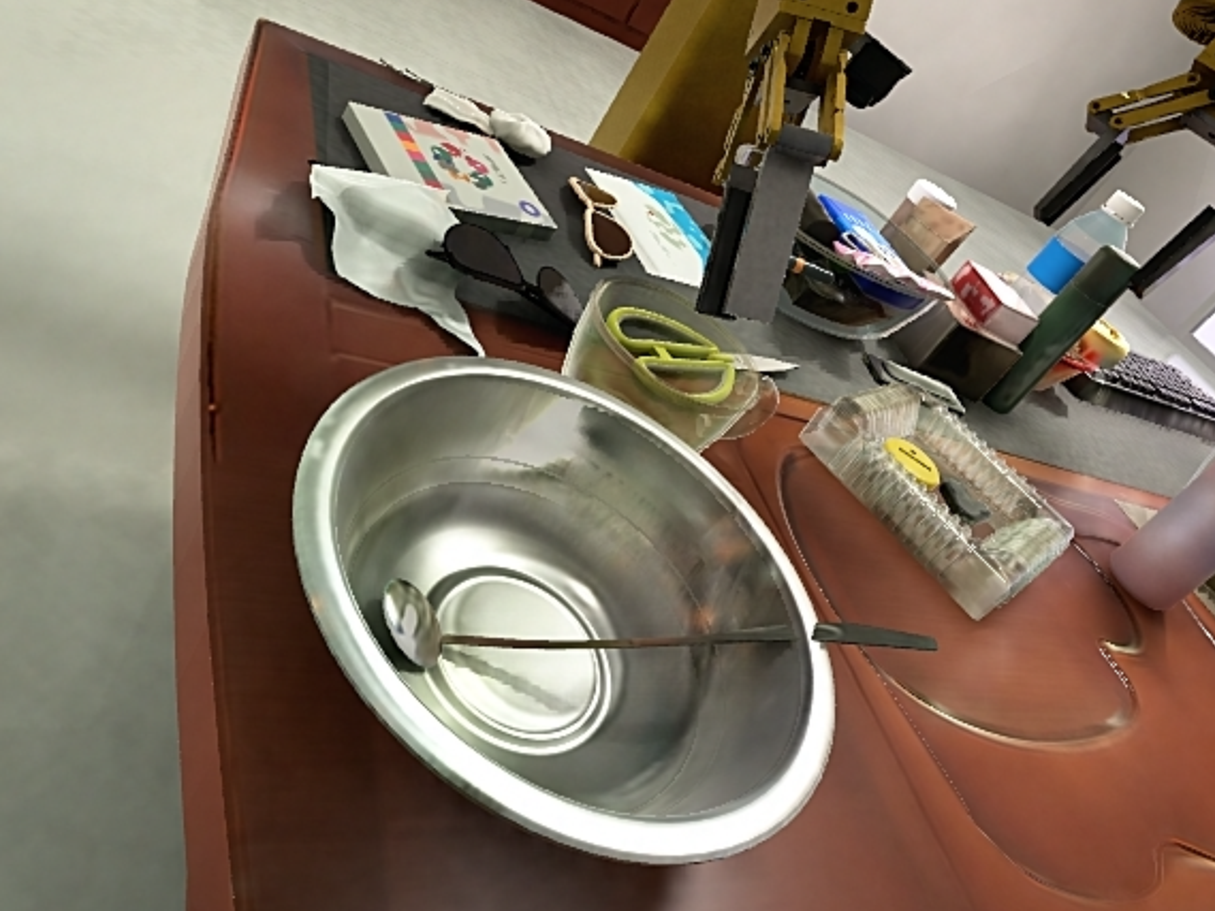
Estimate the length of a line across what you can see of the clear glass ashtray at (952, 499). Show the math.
Real span ≈ 16.9 cm
Edge pixels: (851, 394), (1031, 581)
Span in the image = √((1031 − 851)² + (581 − 394)²) = 260 px
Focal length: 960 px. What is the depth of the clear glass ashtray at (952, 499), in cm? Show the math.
Depth = focal length × real span ÷ span in the image = 960 × 16.9 ÷ 260 = 62.4 cm
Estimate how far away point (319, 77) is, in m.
0.749
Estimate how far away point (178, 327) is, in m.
1.255
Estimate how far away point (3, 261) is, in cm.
118.9
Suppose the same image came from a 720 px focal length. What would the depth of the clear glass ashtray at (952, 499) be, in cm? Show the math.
Depth = focal length × real span ÷ span in the image = 720 × 16.9 ÷ 260 = 46.8 cm
